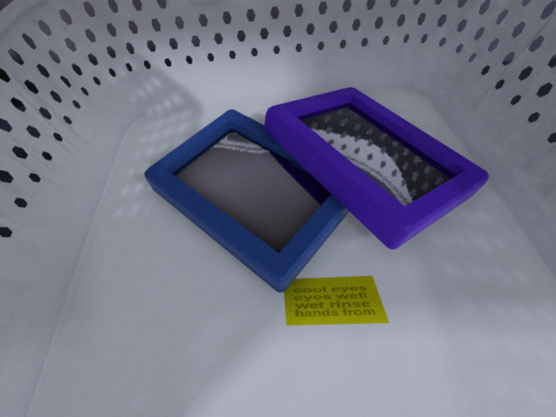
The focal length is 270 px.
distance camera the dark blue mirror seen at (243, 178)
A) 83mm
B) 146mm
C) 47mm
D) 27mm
B
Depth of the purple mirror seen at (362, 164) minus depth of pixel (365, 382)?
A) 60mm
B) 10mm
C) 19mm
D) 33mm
D
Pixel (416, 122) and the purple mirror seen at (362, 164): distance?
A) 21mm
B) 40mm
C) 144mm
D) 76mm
D
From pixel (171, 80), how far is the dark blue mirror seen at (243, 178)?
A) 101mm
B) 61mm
A
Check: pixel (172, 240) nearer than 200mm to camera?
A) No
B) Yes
B
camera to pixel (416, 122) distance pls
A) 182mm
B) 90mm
A
